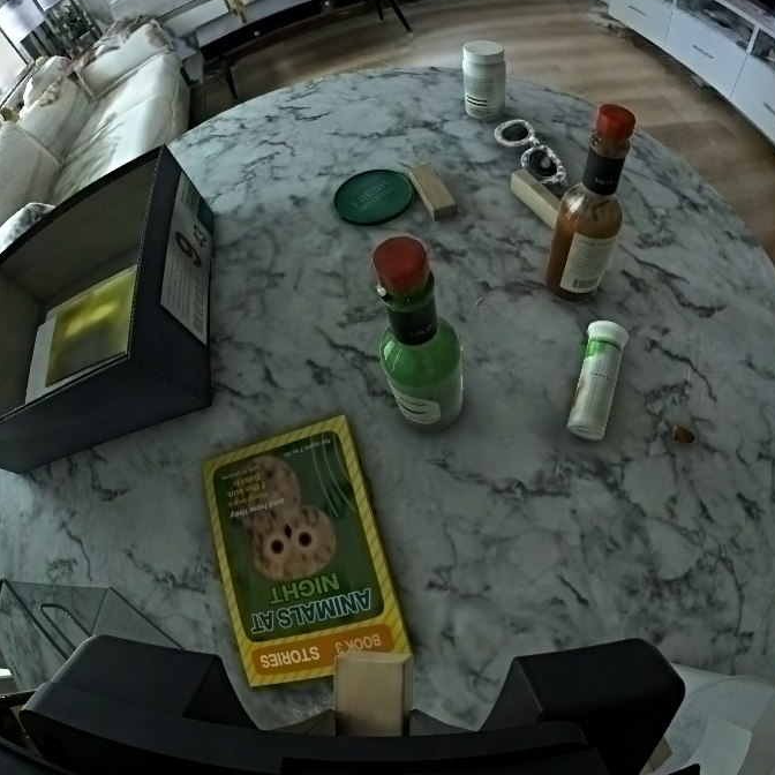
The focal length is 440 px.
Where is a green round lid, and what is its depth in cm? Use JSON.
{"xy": [373, 204], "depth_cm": 40.5}
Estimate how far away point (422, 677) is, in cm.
27.6
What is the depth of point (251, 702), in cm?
28.7
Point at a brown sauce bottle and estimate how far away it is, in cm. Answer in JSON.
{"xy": [578, 219], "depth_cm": 25.7}
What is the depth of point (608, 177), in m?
0.219
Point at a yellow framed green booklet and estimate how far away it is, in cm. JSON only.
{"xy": [283, 529], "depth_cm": 31.5}
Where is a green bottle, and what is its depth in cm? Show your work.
Pixel: (433, 378)
Endpoints: (380, 360), (461, 344)
Apparent span = sqrt((461 - 380)**2 + (360 - 344)**2) = 83 px
Real span ~ 4.7 cm
Depth = focal length * real span / apparent span = 440 * 4.7 / 83 = 24.9 cm
